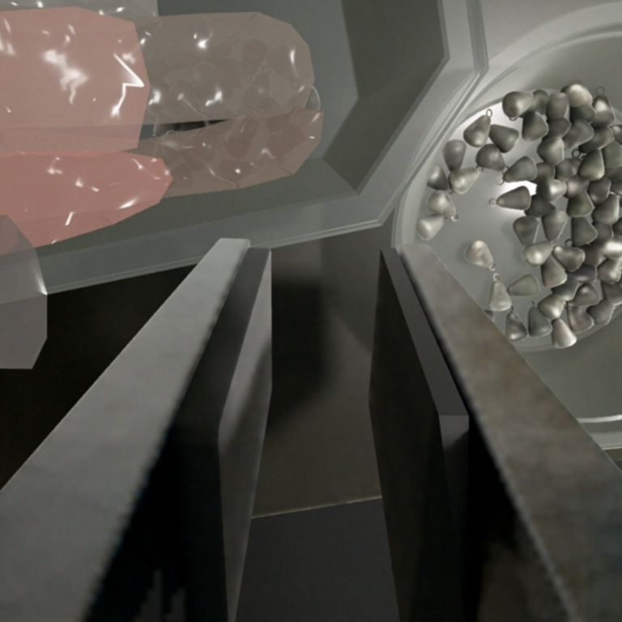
> Which is the closer of the two, the spot at pixel (269,293) or the lead sinker at (468,176)?
[A] the lead sinker at (468,176)
[B] the spot at pixel (269,293)
[B] the spot at pixel (269,293)
> How far away does the spot at pixel (325,240) sit from the point where this was shot?
[A] 8.2 in
[B] 3.9 in
[C] 1.9 in
[A] 8.2 in
> How far away does the spot at pixel (101,356) sit from the point where this was shot?
[A] 8.7 in
[B] 24.6 in
[C] 14.6 in
[D] 5.2 in
[A] 8.7 in
> Is the spot at pixel (534,256) farther from the camera than the spot at pixel (366,563)?
[A] Yes
[B] No
[B] No
> Tell me the distance from the viewpoint to the spot at pixel (359,339).
[A] 12.6 in
[B] 8.5 in
[B] 8.5 in
> Checking: how far is the spot at pixel (149,287) from my camera right now?
[A] 8.4 in
[B] 3.9 in
[C] 18.2 in
[D] 1.8 in
[A] 8.4 in
